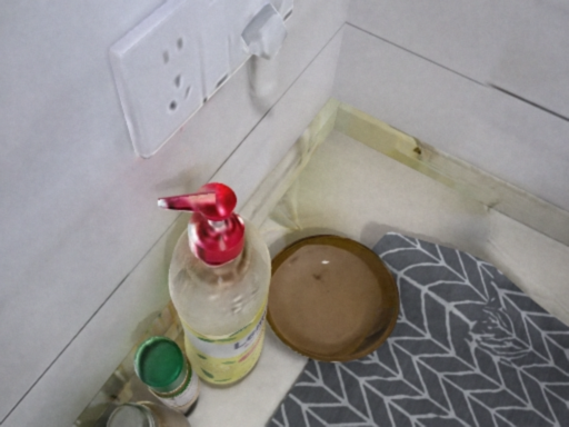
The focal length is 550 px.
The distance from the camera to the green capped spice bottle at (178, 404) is 50 cm.
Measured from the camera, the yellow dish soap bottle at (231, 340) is 42 cm away.
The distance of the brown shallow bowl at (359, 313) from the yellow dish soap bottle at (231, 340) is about 20 cm.
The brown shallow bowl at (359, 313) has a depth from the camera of 59 cm.
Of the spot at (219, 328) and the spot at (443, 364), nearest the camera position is the spot at (219, 328).
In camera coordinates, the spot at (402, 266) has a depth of 58 cm.
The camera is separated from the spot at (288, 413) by 53 cm.
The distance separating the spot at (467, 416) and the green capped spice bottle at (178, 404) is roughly 28 cm.
